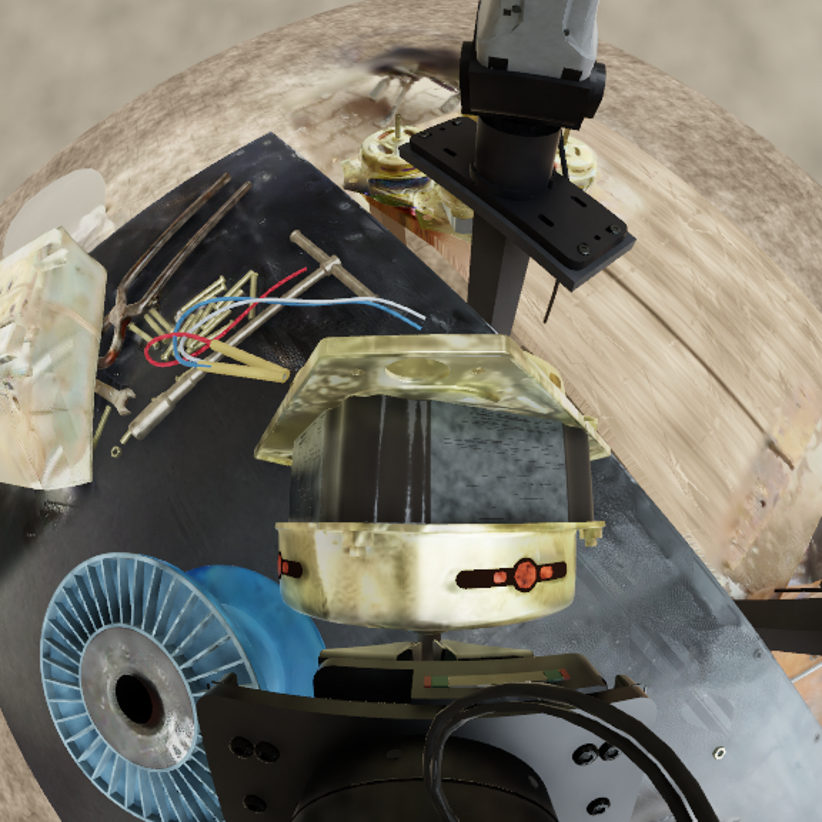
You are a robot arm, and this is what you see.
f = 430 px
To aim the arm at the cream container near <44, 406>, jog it 27 cm to the left and 12 cm up.
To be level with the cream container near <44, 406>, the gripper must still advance 4 cm.
